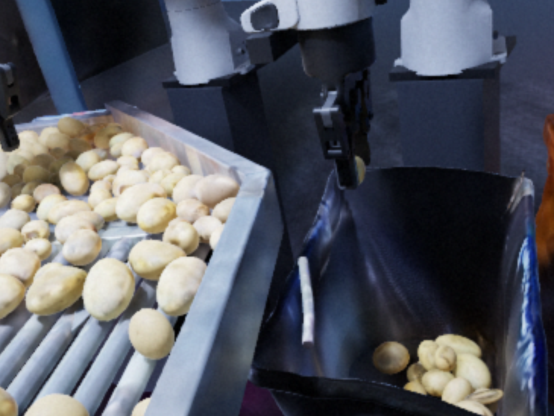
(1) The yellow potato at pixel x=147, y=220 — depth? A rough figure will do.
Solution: Roughly 61 cm.
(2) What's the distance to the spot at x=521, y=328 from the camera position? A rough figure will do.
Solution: Estimated at 56 cm.
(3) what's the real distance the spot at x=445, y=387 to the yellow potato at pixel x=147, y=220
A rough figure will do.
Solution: I'd say 43 cm.
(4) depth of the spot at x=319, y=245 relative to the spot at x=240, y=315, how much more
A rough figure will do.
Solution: I'd say 28 cm.
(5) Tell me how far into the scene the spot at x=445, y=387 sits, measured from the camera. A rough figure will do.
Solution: It's 74 cm away.
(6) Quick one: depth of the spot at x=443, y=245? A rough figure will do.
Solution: Estimated at 81 cm.
